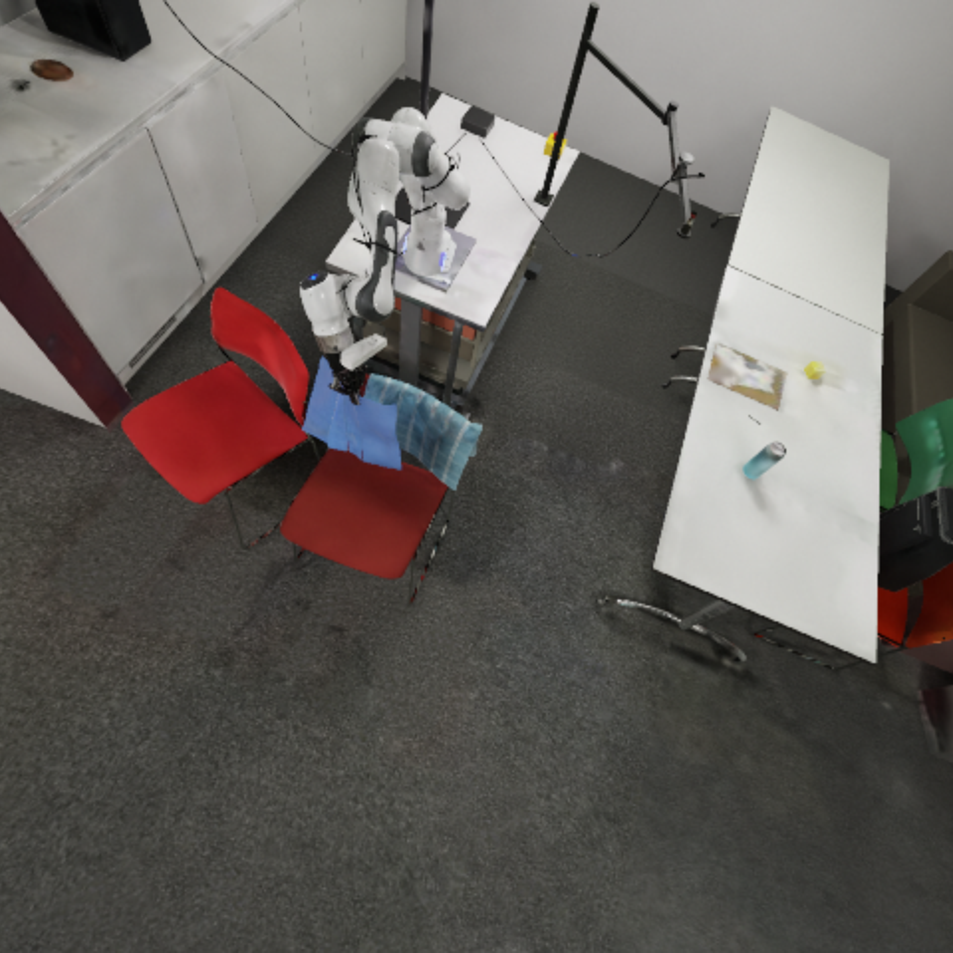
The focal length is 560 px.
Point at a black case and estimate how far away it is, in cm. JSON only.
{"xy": [906, 537], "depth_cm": 199.6}
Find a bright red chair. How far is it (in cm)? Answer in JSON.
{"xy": [241, 437], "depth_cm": 193.7}
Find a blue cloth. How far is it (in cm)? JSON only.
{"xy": [342, 423], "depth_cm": 167.9}
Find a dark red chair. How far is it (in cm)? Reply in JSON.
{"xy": [366, 517], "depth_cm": 189.2}
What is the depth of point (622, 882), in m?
1.964
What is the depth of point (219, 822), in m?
1.794
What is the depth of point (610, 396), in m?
2.947
